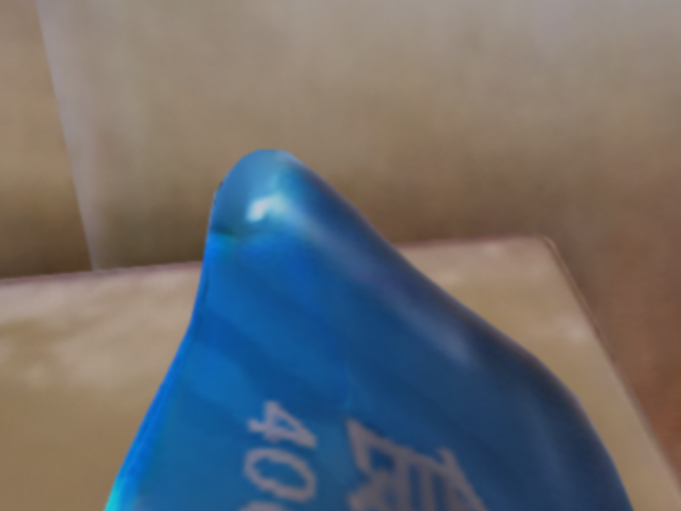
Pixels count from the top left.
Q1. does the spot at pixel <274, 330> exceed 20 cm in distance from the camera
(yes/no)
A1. No.

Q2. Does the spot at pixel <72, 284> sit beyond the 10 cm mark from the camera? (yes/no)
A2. Yes.

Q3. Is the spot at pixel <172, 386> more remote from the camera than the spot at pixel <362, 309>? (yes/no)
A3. No.

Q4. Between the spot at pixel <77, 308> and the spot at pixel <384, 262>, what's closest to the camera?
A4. spot at pixel <384, 262>

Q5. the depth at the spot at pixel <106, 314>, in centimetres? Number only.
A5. 25.6

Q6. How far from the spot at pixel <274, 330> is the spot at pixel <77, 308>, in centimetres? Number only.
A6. 11.0

